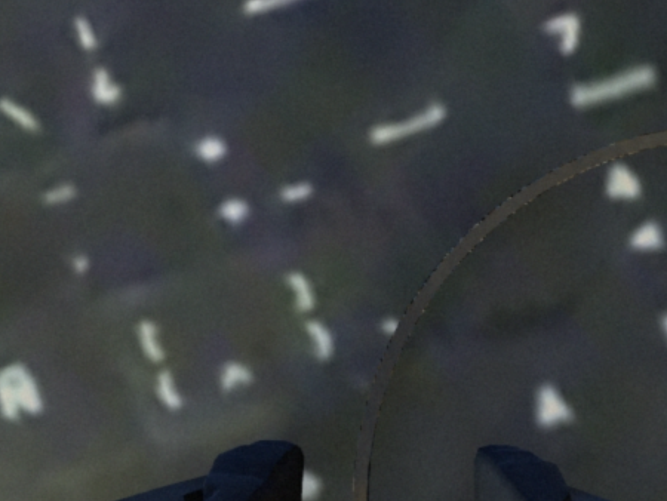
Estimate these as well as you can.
Quick one: depth of the spot at <320, 360>? Tell me briefly.
Answer:
Roughly 0.120 m.
Quick one: depth of the spot at <526, 402>? Tell me briefly.
Answer:
Roughly 0.118 m.
Quick one: depth of the spot at <470, 61>? Tell me briefly.
Answer:
Roughly 0.117 m.
Quick one: depth of the spot at <166, 234>? Tell me briefly.
Answer:
Roughly 0.121 m.
Quick one: depth of the spot at <357, 396>? Tell me briefly.
Answer:
Roughly 0.120 m.
